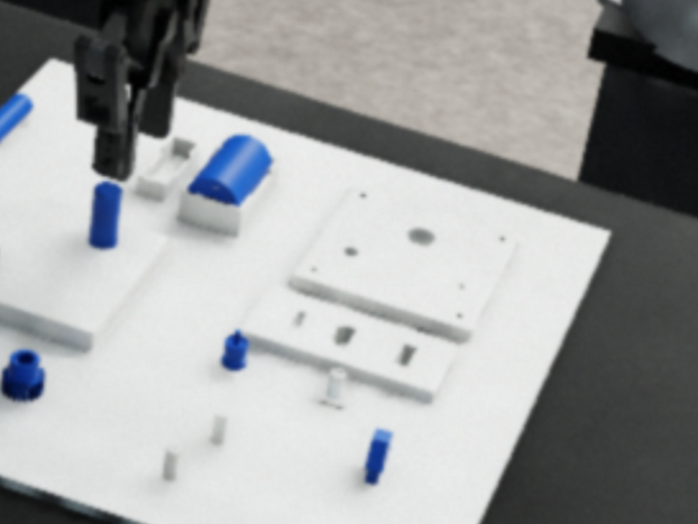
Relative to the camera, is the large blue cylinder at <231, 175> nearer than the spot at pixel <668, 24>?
Yes
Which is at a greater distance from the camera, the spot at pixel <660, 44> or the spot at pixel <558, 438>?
My answer is the spot at pixel <660, 44>.
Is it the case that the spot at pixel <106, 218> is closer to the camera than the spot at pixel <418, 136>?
Yes
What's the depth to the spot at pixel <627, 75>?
Looks like 1.57 metres.
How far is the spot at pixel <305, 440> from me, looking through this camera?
Close to 1.17 metres.
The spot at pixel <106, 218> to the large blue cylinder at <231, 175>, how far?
Looks like 0.09 metres.
